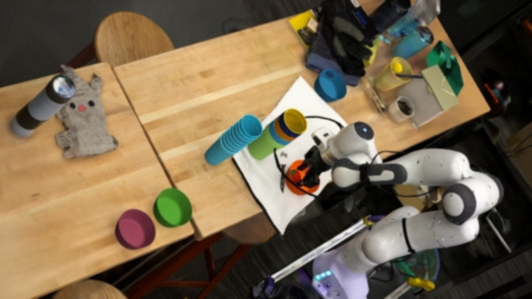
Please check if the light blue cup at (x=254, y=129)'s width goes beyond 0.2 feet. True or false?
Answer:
True.
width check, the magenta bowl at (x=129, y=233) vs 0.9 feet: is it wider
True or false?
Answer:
False.
